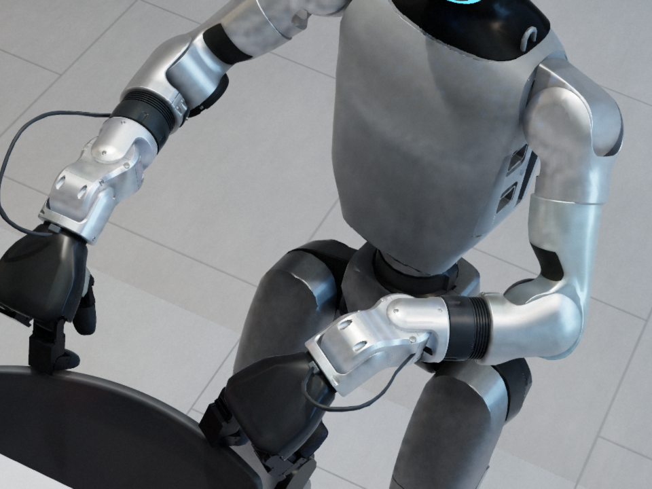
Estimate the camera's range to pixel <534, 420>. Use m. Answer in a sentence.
It's 2.62 meters away.
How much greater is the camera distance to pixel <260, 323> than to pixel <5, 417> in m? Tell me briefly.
0.27 meters more distance.
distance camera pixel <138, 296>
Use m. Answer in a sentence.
It's about 2.69 meters away.
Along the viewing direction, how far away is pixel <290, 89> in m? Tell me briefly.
About 3.14 meters from the camera.
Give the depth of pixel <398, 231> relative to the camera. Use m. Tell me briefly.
Depth: 1.61 meters.
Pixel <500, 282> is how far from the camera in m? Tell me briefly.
Around 2.84 meters.
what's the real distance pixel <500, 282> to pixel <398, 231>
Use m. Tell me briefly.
Somewhere around 1.25 meters.
